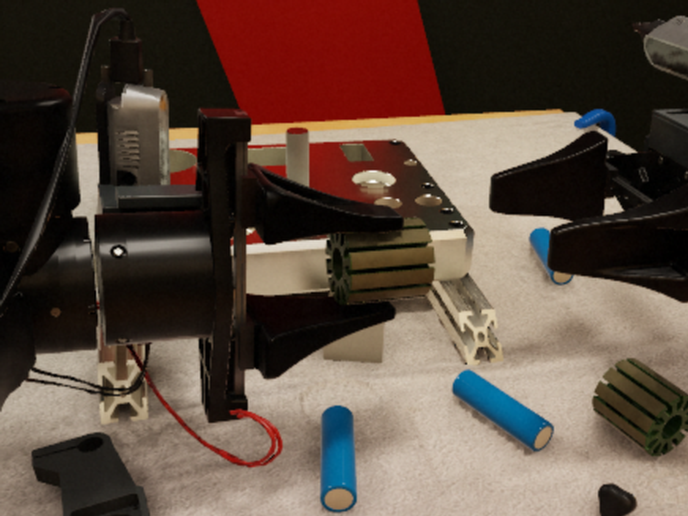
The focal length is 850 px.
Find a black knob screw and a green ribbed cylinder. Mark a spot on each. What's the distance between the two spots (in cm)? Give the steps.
Black knob screw: at (609, 507), depth ≈ 42.4 cm
Green ribbed cylinder: at (387, 259), depth ≈ 39.5 cm
Offset across the image ≈ 16.5 cm
Depth offset = 42.4 - 39.5 = 2.9 cm
Straight-line distance = sqrt(offset across the image^2 + depth offset^2) = sqrt(16.5^2 + 2.9^2) = 16.8 cm
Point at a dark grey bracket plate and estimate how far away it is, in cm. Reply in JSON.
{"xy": [78, 474], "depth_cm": 41.7}
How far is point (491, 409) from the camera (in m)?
0.485
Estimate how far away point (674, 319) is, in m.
0.612
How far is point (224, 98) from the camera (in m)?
1.249
